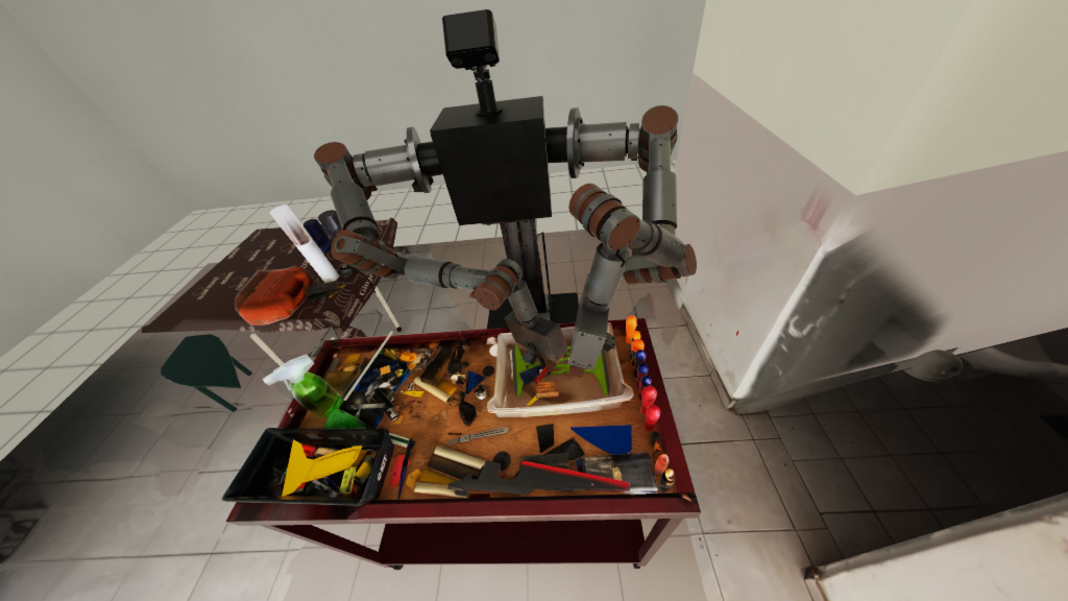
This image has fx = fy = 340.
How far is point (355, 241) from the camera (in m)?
0.678
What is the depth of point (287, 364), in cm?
81.9
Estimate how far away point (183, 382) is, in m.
1.715
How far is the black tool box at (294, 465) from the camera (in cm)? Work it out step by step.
Actual span ≈ 32.7 cm
Edge pixels: (243, 464), (387, 467)
Apparent span = sqrt((387 - 243)^2 + (467 - 464)^2) = 144 px
Distance from the camera = focal length * actual span / apparent span = 340 * 32.7 / 144 = 77.2 cm
